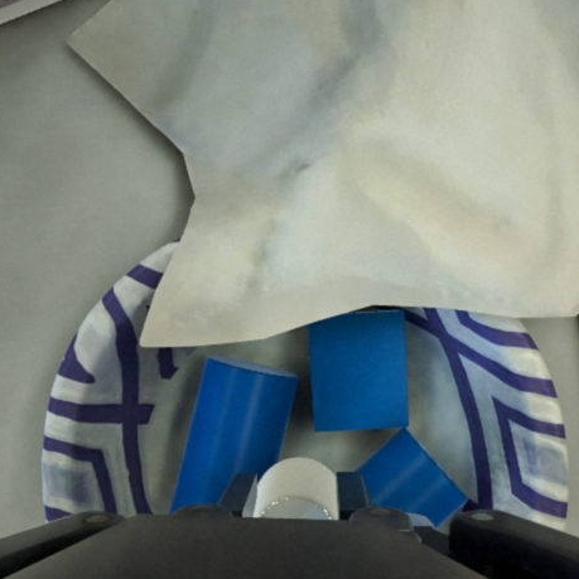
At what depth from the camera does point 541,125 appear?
201mm

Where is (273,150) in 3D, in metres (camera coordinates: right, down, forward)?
(-0.005, -0.043, 0.212)

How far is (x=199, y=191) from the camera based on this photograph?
0.714 feet

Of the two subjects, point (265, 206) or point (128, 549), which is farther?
point (265, 206)

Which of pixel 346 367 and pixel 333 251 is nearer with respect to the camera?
pixel 333 251

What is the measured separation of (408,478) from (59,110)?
6.53 inches

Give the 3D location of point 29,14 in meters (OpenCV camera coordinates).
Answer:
(-0.089, -0.094, 0.239)

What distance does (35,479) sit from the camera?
9.17 inches

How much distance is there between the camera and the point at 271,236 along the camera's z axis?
18.9 cm

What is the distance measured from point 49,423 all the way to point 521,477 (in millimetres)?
135

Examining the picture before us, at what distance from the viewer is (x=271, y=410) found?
20.1cm

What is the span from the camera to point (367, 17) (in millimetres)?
214

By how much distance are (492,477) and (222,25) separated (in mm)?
165

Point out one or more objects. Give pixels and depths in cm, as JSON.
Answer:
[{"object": "crumpled napkin", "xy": [326, 44], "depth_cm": 21.4}, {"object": "blue block", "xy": [367, 394], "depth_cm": 21.0}]

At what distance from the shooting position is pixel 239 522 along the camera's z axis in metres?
0.046

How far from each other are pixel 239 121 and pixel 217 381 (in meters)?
0.083

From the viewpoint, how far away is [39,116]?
0.237 meters

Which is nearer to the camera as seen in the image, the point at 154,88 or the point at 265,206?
the point at 265,206
